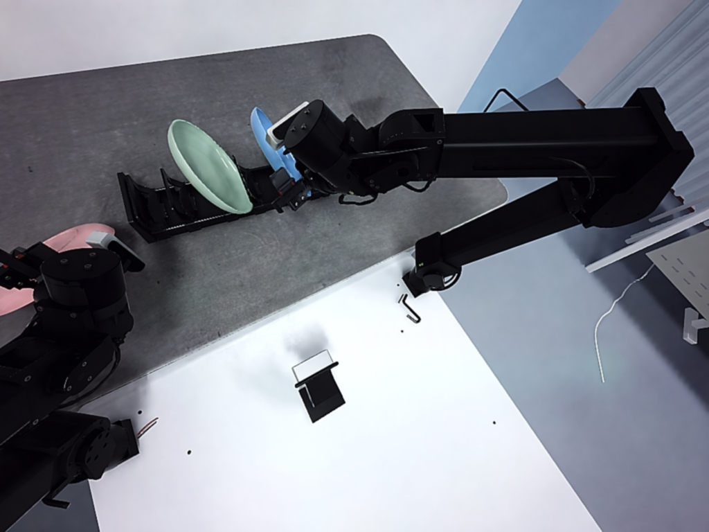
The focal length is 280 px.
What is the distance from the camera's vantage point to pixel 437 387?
1.818 ft

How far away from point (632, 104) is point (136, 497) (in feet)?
2.583

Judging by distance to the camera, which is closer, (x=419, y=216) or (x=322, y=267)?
(x=322, y=267)

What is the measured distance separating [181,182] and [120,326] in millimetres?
372

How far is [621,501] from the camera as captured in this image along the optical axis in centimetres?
126.3

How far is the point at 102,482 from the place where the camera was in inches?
16.12

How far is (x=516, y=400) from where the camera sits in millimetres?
1353

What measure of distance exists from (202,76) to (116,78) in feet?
0.654

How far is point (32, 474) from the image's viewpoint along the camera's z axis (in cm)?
26.9

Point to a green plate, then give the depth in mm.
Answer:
[185, 137], 541 mm

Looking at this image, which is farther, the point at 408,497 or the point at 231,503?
the point at 408,497

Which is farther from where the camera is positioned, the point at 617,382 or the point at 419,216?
the point at 617,382

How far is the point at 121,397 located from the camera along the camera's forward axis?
45.4 centimetres

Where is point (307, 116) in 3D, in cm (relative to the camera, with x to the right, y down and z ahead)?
(-4.9, -15.6, 29.2)

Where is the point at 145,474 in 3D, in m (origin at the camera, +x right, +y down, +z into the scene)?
(-0.315, 0.314, 0.421)

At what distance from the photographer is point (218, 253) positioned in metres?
0.582

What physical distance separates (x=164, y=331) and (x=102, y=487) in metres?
0.227

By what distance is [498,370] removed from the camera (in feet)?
4.577
